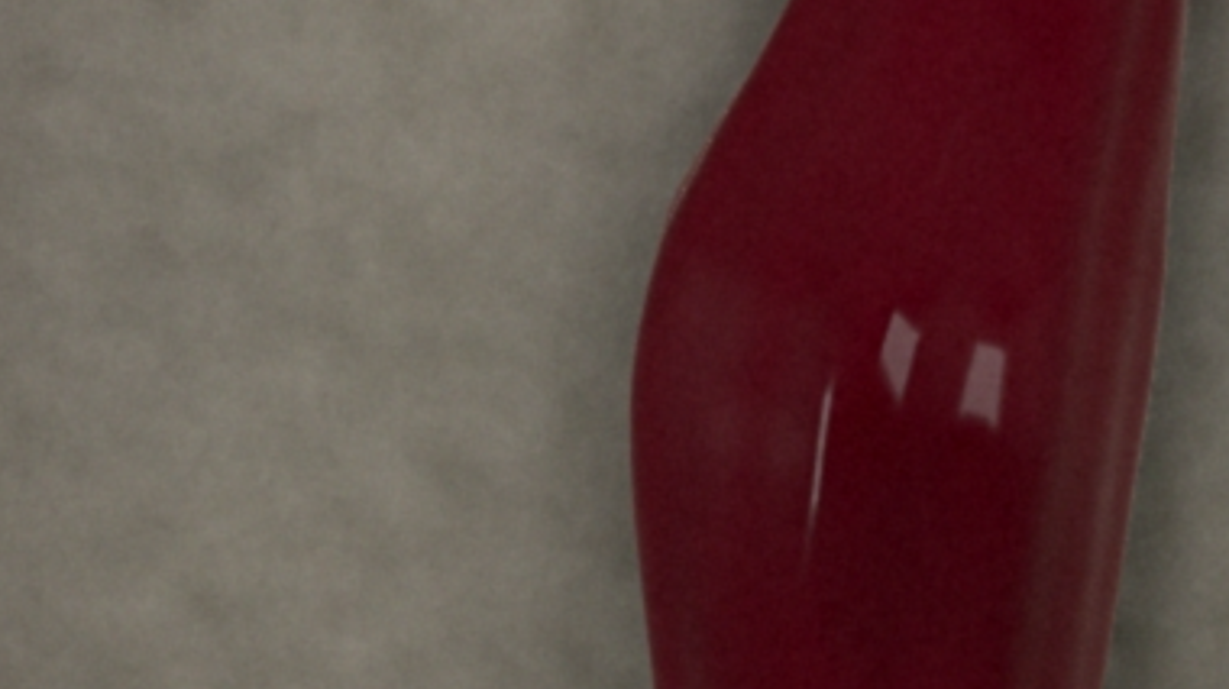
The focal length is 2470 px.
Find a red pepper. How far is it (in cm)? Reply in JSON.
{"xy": [865, 428], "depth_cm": 18.4}
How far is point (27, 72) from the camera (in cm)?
22.7
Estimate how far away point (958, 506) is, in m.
0.19
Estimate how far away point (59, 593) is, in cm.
23.8
